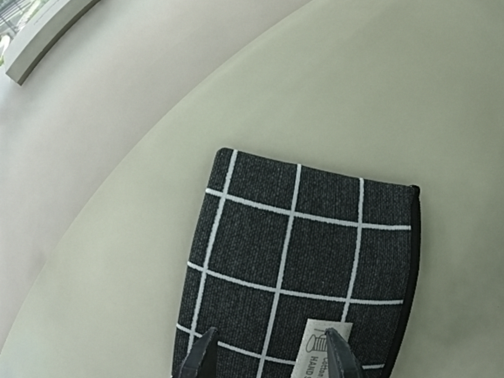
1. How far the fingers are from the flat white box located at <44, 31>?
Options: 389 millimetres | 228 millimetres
389 millimetres
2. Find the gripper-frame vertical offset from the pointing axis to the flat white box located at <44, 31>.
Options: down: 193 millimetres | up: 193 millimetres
up: 193 millimetres
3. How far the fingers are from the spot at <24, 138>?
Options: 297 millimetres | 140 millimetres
297 millimetres
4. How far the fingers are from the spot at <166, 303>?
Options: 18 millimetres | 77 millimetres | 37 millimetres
77 millimetres
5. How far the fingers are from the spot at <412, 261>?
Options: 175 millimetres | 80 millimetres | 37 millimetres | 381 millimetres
80 millimetres
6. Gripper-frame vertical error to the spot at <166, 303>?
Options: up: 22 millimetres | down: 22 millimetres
down: 22 millimetres
